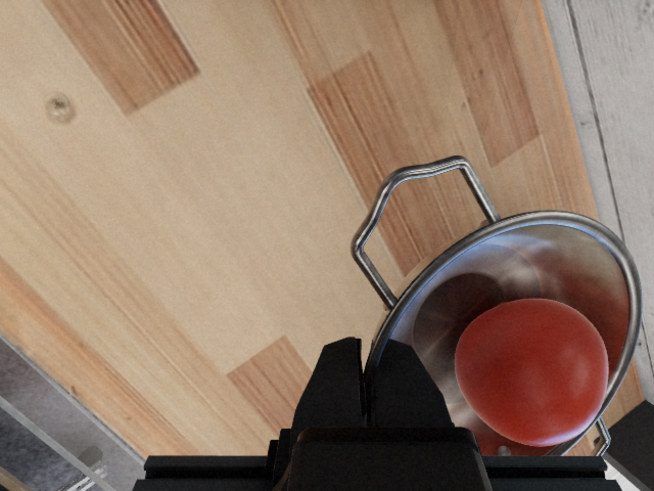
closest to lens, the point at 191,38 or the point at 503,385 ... point at 503,385
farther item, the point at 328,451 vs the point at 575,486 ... point at 575,486
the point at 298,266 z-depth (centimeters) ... 21.3
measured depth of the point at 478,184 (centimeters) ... 11.8
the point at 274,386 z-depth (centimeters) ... 22.9
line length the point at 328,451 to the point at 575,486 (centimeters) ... 6.1
